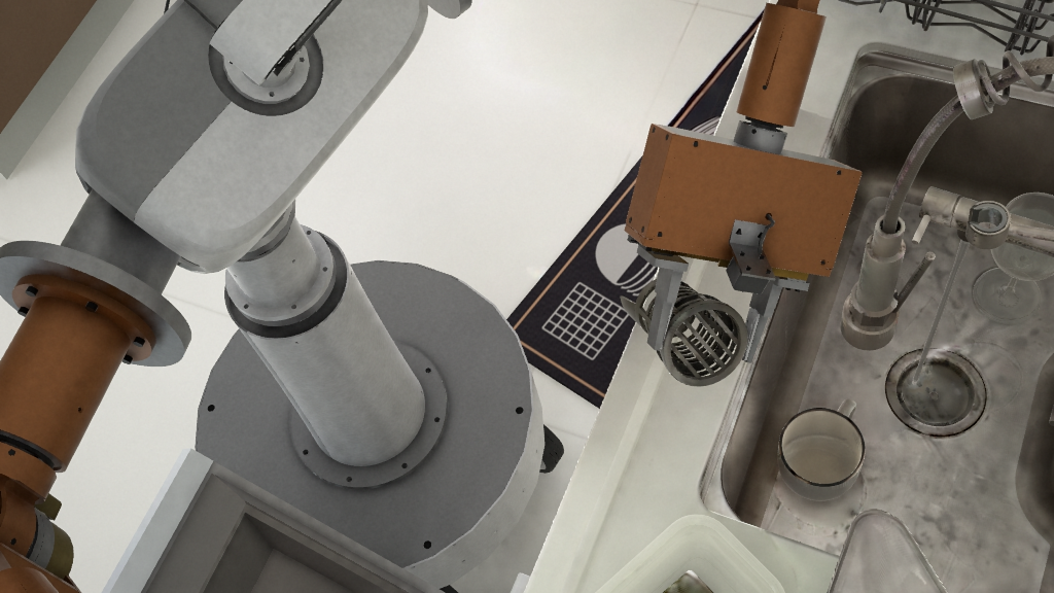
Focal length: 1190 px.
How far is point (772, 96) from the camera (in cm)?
83.9
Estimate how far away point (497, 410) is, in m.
1.83
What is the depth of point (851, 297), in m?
1.03
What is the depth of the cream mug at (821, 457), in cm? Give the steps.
Actual size ≈ 10.3 cm
Edges: (811, 408), (831, 499)
Size in the image = √((831 − 811)² + (499 − 408)²) = 93 px
Distance = focal length × actual size ÷ size in the image = 1190 × 10.3 ÷ 93 = 131.8 cm
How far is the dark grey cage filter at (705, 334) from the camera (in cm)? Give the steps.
Actual size ≈ 7.1 cm
Edges: (688, 384), (719, 299)
Size in the image = √((719 − 688)² + (384 − 299)²) = 90 px
Distance = focal length × actual size ÷ size in the image = 1190 × 7.1 ÷ 90 = 93.9 cm
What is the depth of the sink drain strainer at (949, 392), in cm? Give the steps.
Actual size ≈ 11.8 cm
Edges: (885, 392), (987, 392)
Size in the image = 987 − 885 = 102 px
Distance = focal length × actual size ÷ size in the image = 1190 × 11.8 ÷ 102 = 137.7 cm
